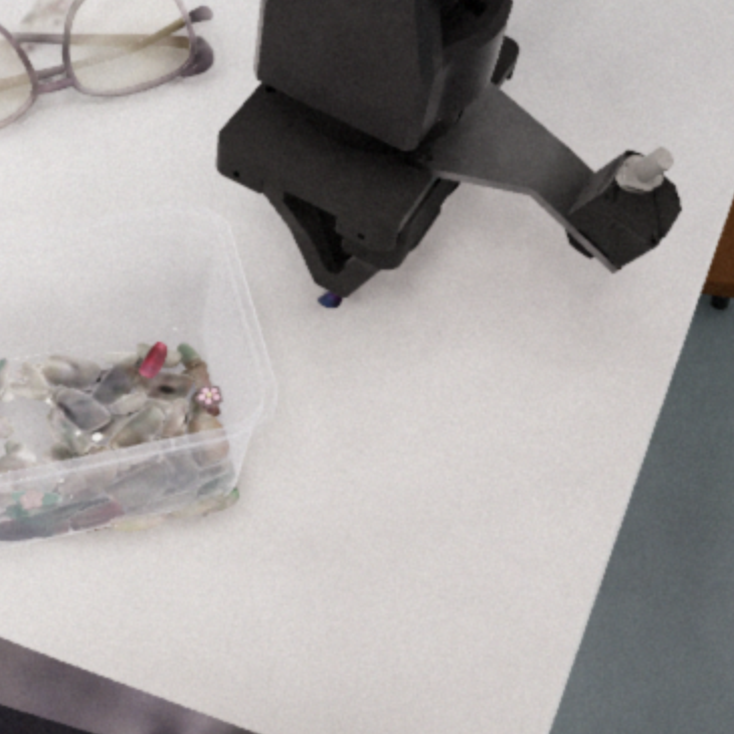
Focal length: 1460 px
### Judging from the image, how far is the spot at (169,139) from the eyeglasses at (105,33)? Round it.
Approx. 0.05 meters.

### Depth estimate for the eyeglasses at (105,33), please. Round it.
Approx. 0.64 meters.

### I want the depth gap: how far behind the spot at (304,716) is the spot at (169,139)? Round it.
Approx. 0.18 meters.

